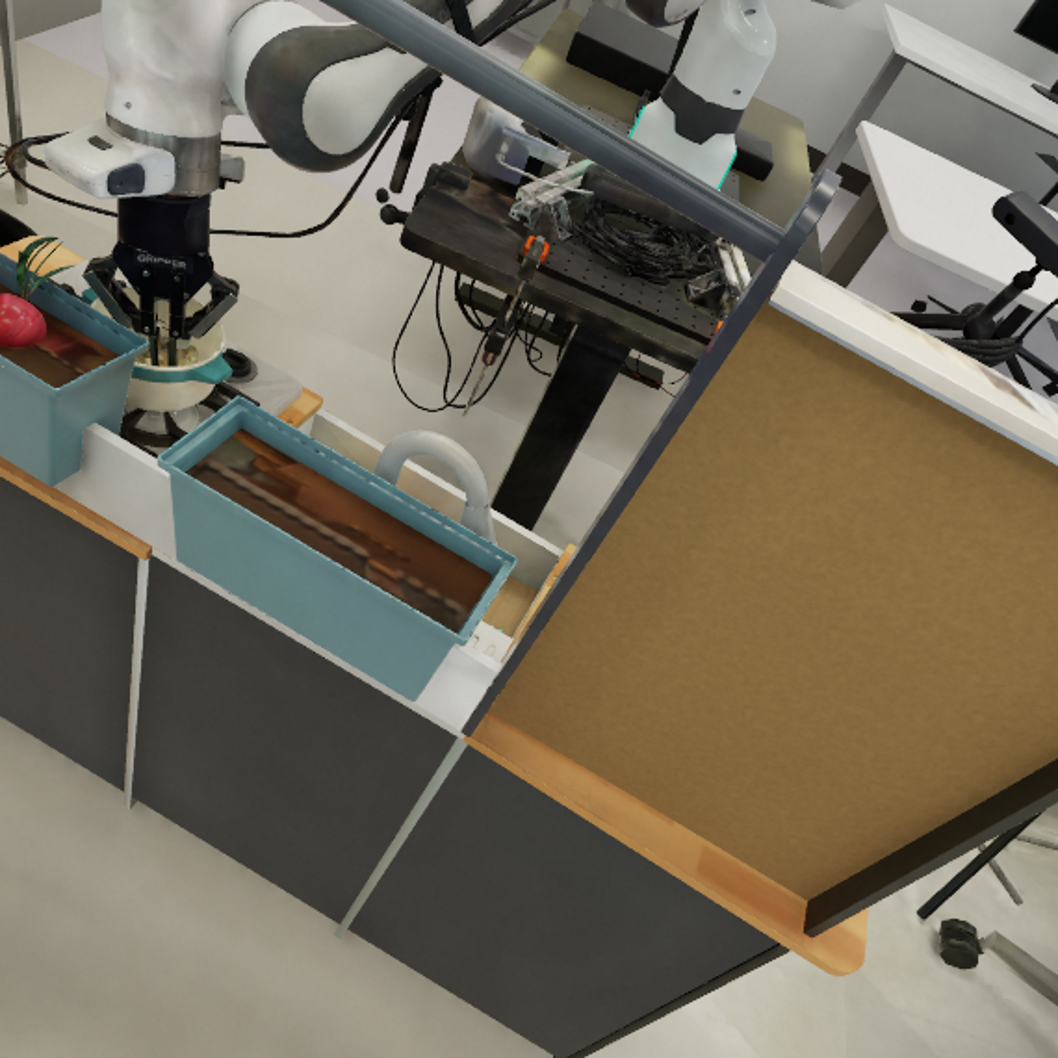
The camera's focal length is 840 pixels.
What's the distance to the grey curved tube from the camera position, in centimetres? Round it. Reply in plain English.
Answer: I'd estimate 65 cm.
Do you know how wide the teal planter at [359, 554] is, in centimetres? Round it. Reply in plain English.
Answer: About 14 cm.
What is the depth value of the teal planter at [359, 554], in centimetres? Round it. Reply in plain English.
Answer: 64 cm, roughly.
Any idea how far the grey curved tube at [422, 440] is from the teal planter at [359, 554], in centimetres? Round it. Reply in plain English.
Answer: 10 cm
